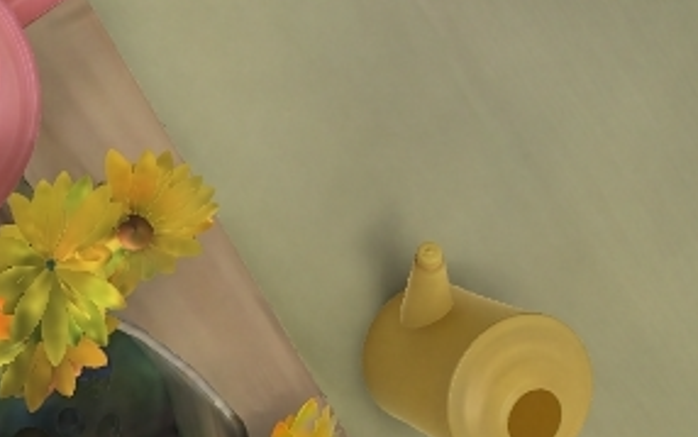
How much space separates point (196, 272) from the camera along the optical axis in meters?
0.520

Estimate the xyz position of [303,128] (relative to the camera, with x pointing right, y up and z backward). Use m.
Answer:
(-0.029, 0.058, -0.586)

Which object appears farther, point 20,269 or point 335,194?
point 335,194

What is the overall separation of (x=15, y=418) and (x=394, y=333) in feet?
1.042

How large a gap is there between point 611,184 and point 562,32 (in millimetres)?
116

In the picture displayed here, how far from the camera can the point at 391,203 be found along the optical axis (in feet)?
2.027

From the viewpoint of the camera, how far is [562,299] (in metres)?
0.682

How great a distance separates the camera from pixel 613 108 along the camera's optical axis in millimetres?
681

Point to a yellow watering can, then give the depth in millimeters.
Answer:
(477, 406), 523 millimeters

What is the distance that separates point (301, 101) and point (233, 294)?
13.5 centimetres

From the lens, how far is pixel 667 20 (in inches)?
27.21

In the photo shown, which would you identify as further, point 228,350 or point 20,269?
point 228,350

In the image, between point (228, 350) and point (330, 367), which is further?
point (330, 367)

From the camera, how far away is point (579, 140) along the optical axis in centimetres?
67.2

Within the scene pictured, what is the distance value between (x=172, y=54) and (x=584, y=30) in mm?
296

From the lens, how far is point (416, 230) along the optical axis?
628 millimetres

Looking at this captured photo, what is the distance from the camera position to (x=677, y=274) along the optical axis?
72.2 cm

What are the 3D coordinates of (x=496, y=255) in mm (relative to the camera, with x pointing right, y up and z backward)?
(102, -25, -655)
